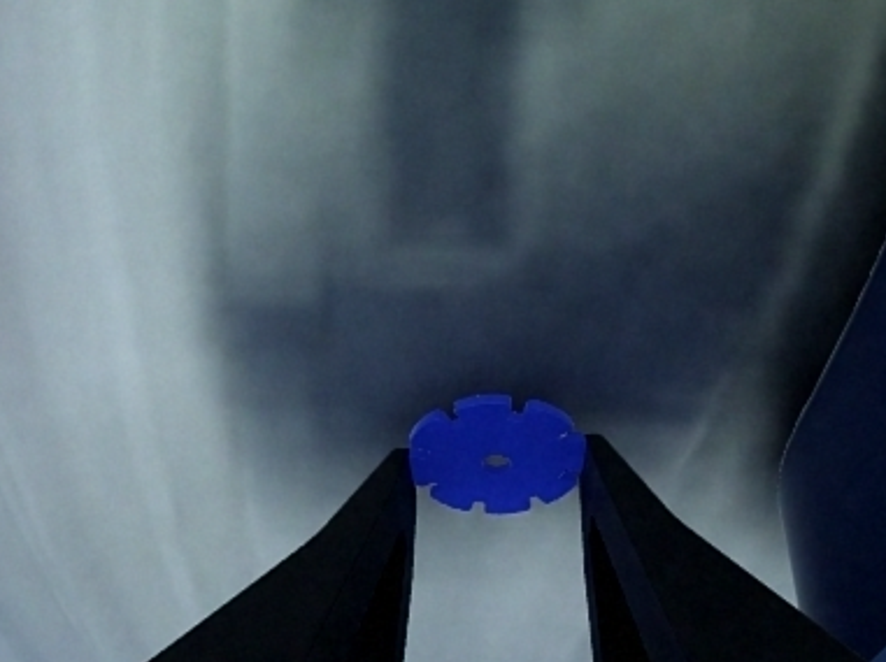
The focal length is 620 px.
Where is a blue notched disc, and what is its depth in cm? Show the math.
Location: (487, 433)
Edge pixels: (409, 455), (583, 455)
Size in pixels = 583 - 409 = 174 px
Physical size ≈ 3.1 cm
Depth = focal length × physical size / size in pixels = 620 × 3.1 / 174 = 11.0 cm
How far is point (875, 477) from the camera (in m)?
0.084
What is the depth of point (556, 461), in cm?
10.9
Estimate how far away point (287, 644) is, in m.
0.056
